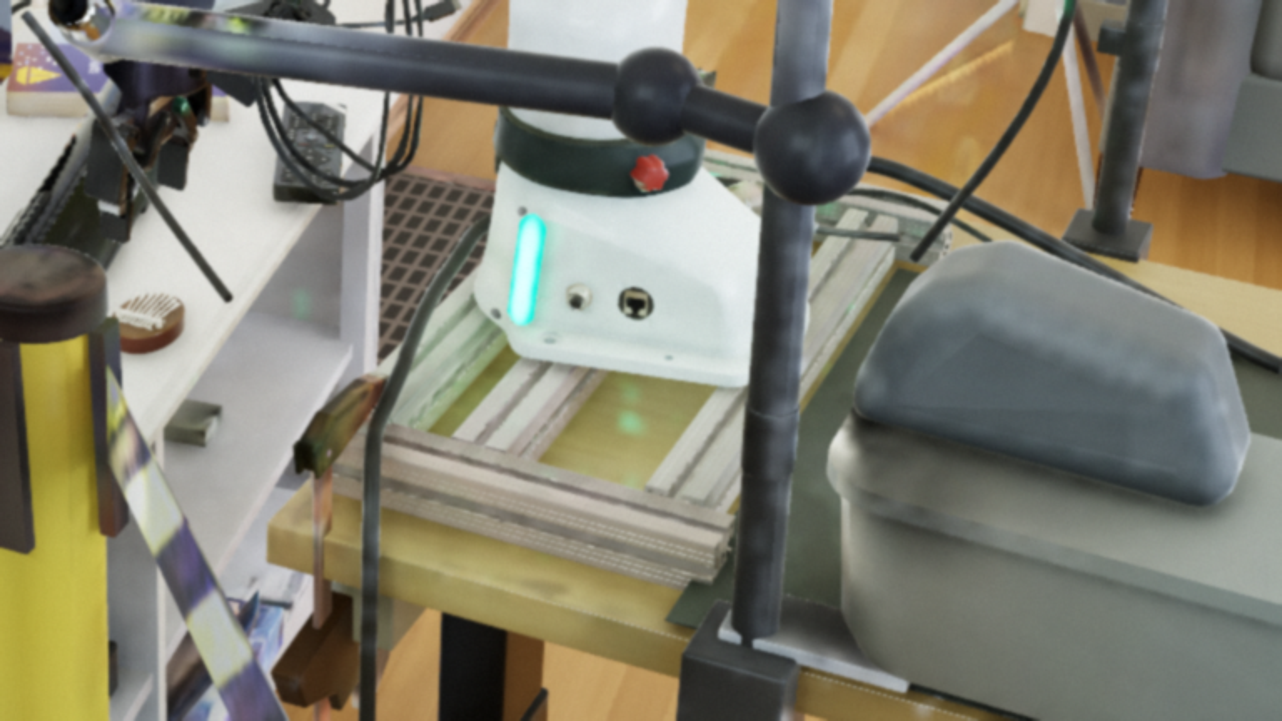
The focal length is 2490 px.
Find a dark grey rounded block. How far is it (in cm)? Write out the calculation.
Position in the image: (997, 342)
Endpoints: (889, 316), (1245, 413)
Span in pixels = sqrt((1245 - 889)^2 + (413 - 316)^2) = 369 px
Real span ≈ 19.4 cm
Distance from the camera = focal length * real span / span in pixels = 2490 * 19.4 / 369 = 130.9 cm
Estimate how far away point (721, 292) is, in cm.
157.4
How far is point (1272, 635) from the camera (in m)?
1.257
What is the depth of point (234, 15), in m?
1.272
